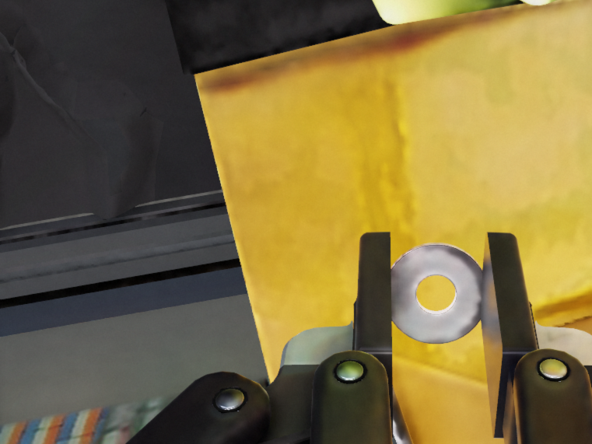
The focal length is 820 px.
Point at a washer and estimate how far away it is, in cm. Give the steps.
Position in the image: (457, 272)
Endpoints: (436, 242), (436, 343)
Span in the image = 343 - 242 = 101 px
Physical span: about 2.3 cm
Distance from the camera = focal length * physical span / span in the image = 820 * 2.3 / 101 = 18.7 cm
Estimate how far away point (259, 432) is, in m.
0.124
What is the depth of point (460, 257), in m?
0.177
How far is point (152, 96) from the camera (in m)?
1.156
